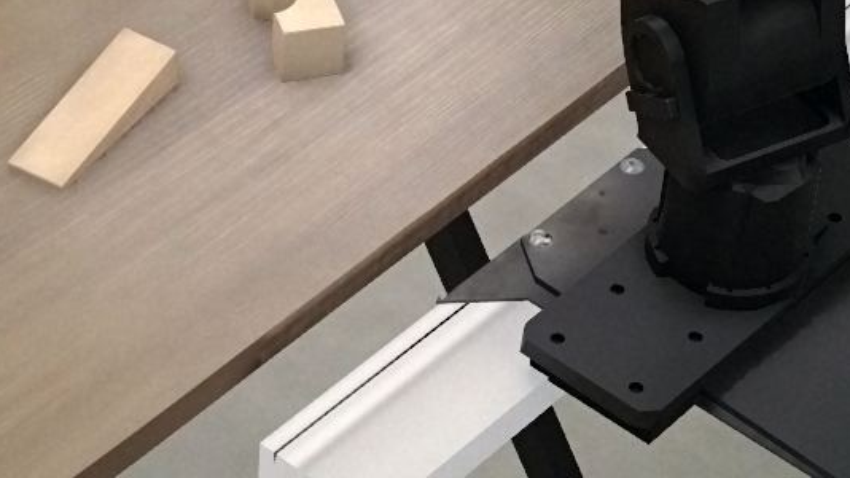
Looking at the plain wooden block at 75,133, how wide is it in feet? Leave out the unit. 0.1
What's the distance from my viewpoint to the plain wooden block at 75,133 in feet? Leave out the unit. 4.6
